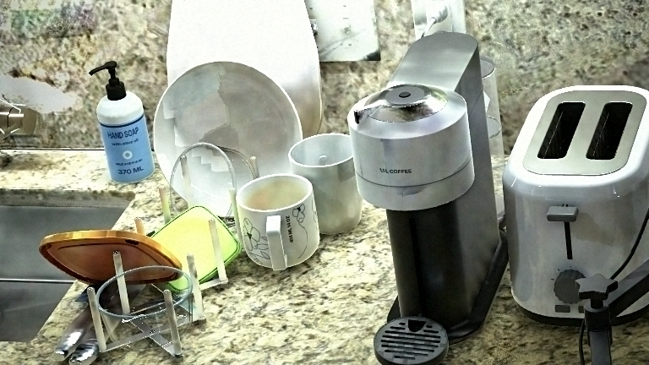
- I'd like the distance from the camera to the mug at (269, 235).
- Approximately 2.54 m.
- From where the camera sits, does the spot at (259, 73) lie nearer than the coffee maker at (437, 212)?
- No.
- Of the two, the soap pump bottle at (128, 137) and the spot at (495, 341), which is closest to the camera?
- The spot at (495, 341).
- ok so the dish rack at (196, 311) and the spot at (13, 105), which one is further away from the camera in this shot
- The spot at (13, 105).
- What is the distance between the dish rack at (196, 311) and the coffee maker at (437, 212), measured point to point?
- Approximately 0.37 m.
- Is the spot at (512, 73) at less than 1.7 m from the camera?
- No.
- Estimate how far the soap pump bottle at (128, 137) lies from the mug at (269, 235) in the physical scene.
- Approximately 0.40 m.
